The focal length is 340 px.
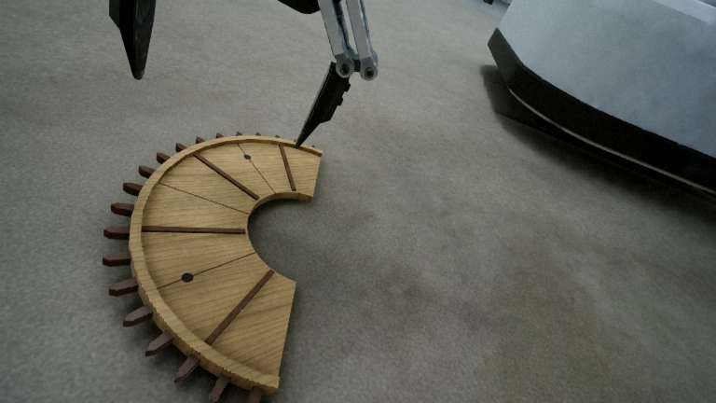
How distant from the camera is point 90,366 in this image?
17.7cm

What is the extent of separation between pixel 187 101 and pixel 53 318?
267 millimetres

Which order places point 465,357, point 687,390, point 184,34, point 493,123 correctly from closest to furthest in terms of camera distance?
1. point 465,357
2. point 687,390
3. point 184,34
4. point 493,123

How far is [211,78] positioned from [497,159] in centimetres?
43.1

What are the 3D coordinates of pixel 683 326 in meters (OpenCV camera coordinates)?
(0.353, 0.135, 0.364)

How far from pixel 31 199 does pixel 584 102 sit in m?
0.68

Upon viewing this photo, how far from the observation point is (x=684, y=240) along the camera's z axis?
530mm

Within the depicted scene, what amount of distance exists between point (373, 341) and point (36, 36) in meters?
0.49

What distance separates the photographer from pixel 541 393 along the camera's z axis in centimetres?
24.9

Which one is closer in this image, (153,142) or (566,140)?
(153,142)

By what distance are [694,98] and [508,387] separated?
21.22 inches

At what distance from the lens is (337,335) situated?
232mm

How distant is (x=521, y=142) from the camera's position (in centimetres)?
62.3

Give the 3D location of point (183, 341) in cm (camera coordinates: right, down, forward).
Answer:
(-9.4, 7.5, 18.1)

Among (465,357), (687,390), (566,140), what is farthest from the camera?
(566,140)

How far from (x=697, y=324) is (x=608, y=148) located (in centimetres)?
29.3

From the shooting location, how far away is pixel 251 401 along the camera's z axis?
0.18 metres

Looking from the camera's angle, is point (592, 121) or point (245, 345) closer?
point (245, 345)

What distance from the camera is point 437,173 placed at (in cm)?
44.0

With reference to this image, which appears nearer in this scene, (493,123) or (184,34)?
(184,34)

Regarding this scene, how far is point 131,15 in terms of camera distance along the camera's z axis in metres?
0.17

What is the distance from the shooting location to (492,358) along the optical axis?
25.8cm

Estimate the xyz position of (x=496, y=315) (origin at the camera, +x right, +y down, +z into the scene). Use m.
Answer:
(0.120, 0.099, 0.291)
